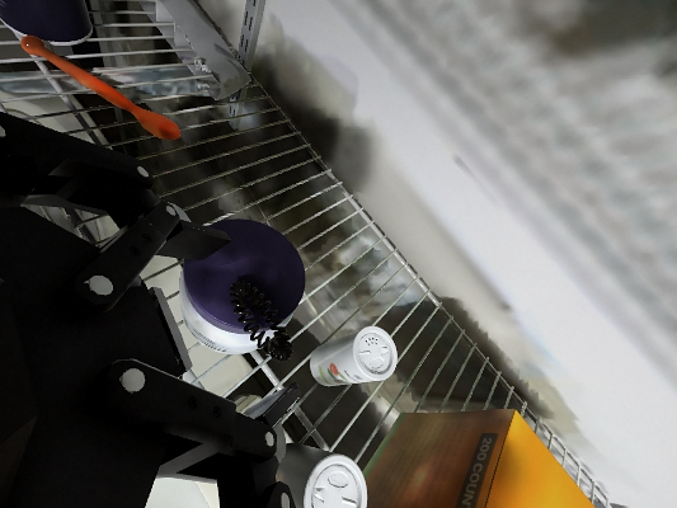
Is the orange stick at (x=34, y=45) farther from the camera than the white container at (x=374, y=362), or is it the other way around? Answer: The orange stick.
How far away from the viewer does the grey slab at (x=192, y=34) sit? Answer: ~37.3 cm.
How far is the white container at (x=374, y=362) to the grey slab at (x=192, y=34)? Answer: ~46.6 cm.
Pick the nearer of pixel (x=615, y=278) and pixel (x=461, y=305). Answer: Pixel (x=615, y=278).
